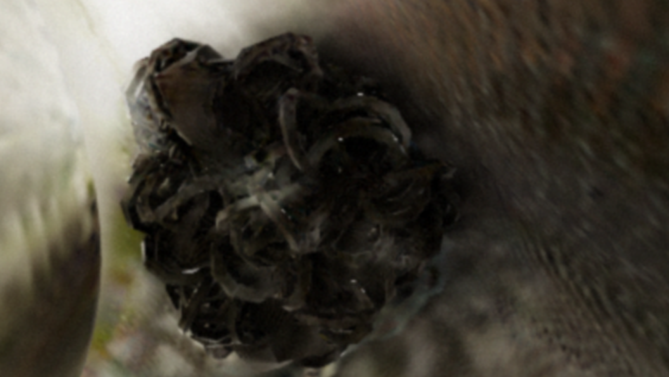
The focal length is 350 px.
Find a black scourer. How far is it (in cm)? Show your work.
Location: (232, 232)
Opposite edges: (145, 57), (376, 315)
Span in the image = √((376 - 145)² + (315 - 57)²) = 346 px
Actual span ≈ 10.8 cm
Distance from the camera = focal length × actual span / span in the image = 350 × 10.8 / 346 = 10.9 cm
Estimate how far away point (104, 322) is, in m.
0.16
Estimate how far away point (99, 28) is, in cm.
11.9
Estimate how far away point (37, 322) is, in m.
0.08
